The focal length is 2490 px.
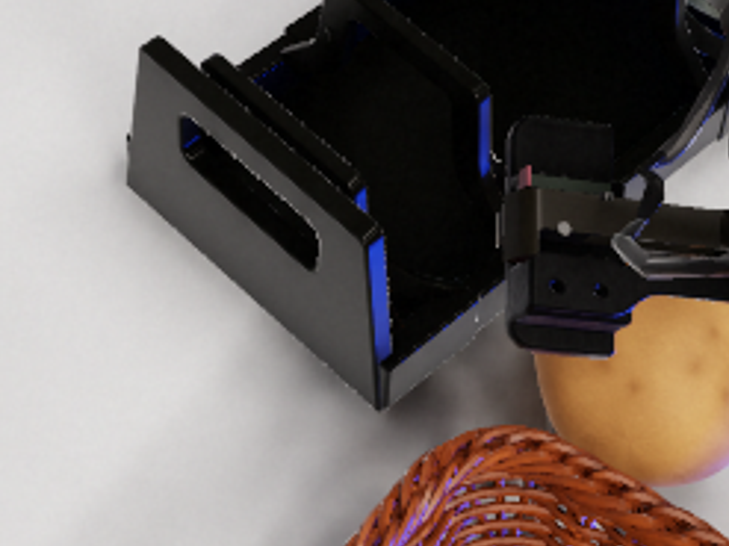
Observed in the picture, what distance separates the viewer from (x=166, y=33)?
2.805 ft

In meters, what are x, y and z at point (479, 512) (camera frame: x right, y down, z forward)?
(0.032, 0.066, 0.683)

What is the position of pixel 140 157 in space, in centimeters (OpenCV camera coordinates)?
(-7.1, -3.6, 78.9)

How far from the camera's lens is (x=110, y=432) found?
75.7cm

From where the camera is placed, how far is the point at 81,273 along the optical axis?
2.600 feet

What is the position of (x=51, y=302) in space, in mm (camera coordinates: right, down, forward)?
(-98, 9, 785)

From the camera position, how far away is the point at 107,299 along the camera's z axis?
78.7cm

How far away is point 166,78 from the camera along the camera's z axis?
741 mm

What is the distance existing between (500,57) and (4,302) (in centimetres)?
18.8

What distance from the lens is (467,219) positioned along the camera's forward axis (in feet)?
2.634

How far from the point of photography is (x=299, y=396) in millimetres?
767

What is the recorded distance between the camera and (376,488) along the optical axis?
2.452ft

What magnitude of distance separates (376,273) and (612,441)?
0.273ft

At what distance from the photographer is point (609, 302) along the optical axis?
61.5 cm
